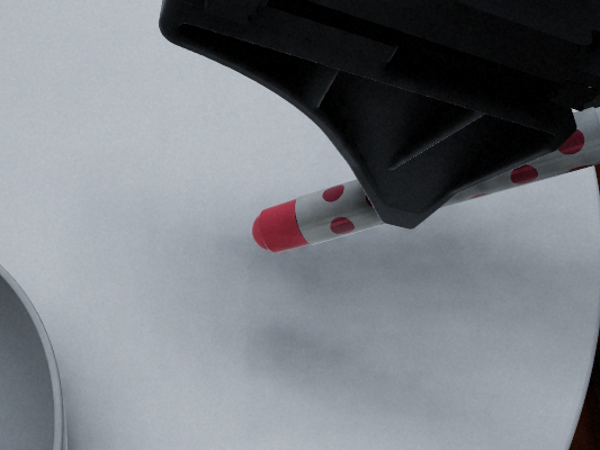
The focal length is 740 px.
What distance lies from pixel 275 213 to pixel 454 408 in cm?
9.5

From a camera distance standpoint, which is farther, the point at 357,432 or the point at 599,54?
the point at 357,432

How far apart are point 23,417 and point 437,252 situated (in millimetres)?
168

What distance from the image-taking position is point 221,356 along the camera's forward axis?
0.905 feet

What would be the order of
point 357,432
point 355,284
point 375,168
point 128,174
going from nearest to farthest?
point 375,168 < point 357,432 < point 355,284 < point 128,174

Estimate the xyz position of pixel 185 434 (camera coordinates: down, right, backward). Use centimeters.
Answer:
(7.3, -4.0, -25.8)

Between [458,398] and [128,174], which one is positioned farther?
[128,174]

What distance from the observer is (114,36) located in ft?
1.256

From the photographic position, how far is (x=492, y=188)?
233 millimetres

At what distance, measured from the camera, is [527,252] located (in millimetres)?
303

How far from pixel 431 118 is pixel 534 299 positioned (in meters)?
0.125

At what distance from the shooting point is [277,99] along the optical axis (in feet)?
1.166

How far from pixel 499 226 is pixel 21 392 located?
0.642 feet

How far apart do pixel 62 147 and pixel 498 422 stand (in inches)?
8.70

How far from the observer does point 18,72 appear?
14.45 inches

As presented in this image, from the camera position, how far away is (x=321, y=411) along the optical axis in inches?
10.35

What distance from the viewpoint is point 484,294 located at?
0.291 m

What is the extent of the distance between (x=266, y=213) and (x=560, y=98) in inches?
4.89

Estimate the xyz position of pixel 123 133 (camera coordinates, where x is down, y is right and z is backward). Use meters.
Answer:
(-0.043, -0.082, -0.343)

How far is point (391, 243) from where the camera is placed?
0.306m

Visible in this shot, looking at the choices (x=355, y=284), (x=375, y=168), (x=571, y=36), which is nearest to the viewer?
(x=571, y=36)

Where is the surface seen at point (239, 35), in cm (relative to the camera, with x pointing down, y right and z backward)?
(-3.9, -1.3, -15.3)

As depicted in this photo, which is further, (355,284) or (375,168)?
(355,284)
